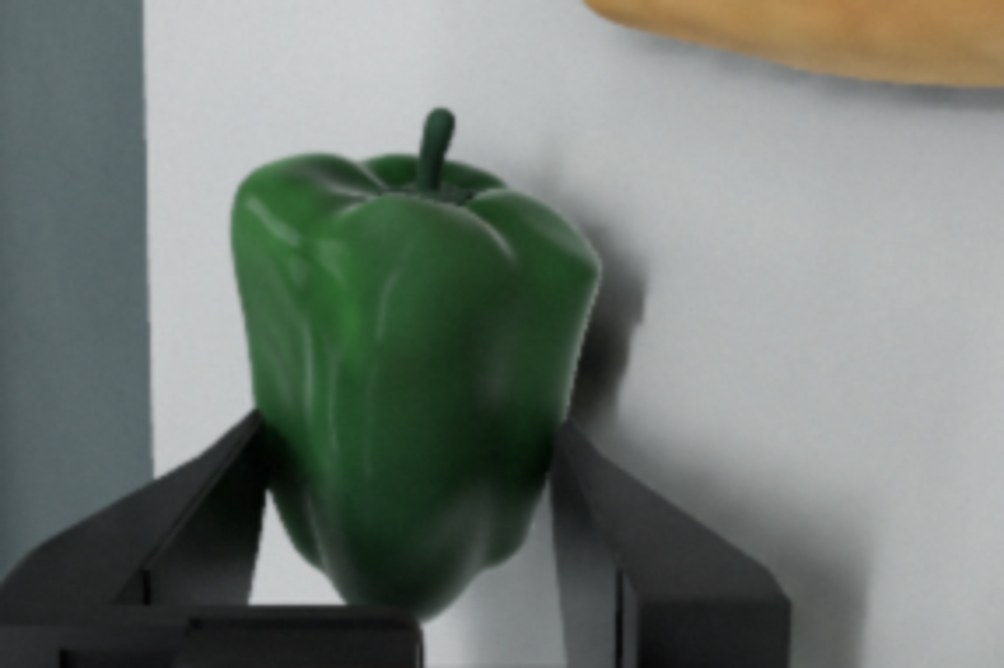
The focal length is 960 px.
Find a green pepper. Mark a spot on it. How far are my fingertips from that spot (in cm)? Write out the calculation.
Where the fingertips would meet: pixel (414, 433), depth ~ 20.4 cm
Green pepper: pixel (439, 386), depth ~ 15.4 cm
Ahead = object depth - fingertip depth = 15.4 - 20.4 = -5.0 cm
Right of the fingertips ~ 0.6 cm
Down from the fingertips ~ -2.0 cm
Total distance = sqrt(ahead**2 + right**2 + down**2) = sqrt((-5.0)**2 + 0.6**2 + (-2.0)**2) = 5.4 cm
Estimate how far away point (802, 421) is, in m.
0.173
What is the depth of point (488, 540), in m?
0.187
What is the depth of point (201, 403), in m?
0.367
